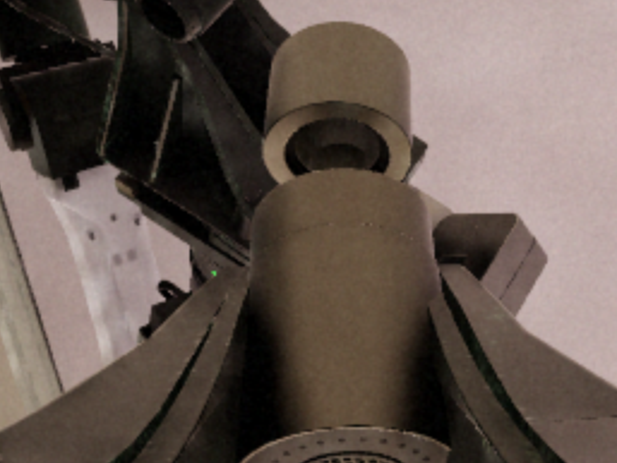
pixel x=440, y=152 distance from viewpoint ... 96.0 centimeters.
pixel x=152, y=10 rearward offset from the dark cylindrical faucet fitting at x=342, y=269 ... 18.2 centimeters.
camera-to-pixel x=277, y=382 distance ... 12.0 centimeters.
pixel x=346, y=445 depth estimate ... 11.7 centimeters.
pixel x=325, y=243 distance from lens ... 13.0 centimeters.
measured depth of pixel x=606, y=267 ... 95.1 centimeters.
